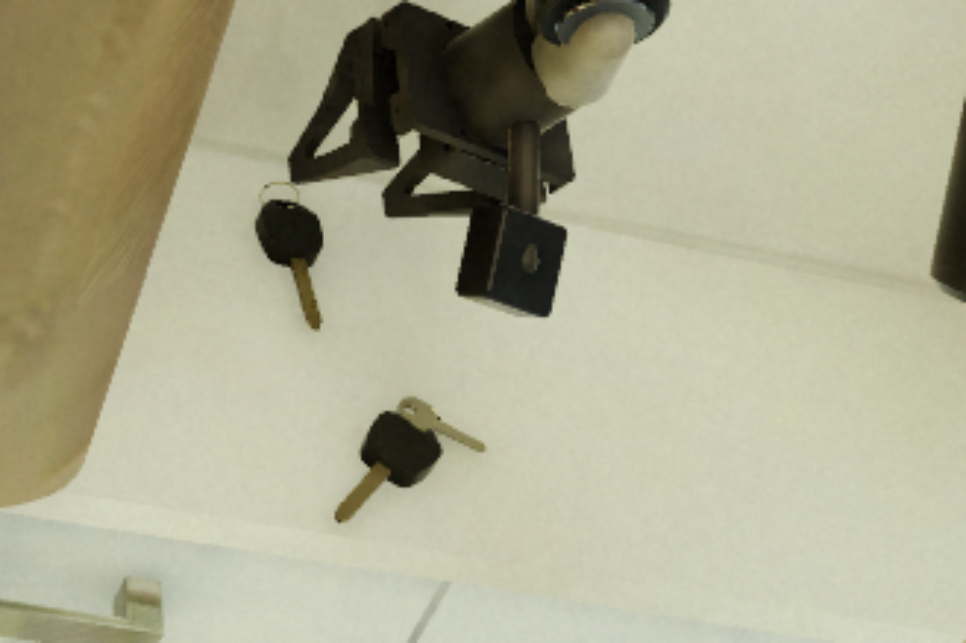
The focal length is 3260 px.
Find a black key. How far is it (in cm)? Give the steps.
Location: (409, 456)
Edges: (377, 417), (413, 486)
Apparent span = √((413 − 377)² + (486 − 417)²) = 78 px
Actual span ≈ 3.6 cm
Distance = focal length × actual span / apparent span = 3260 × 3.6 / 78 = 150.5 cm
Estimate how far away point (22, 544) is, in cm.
142.3
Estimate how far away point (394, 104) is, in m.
1.430
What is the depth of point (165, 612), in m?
1.467
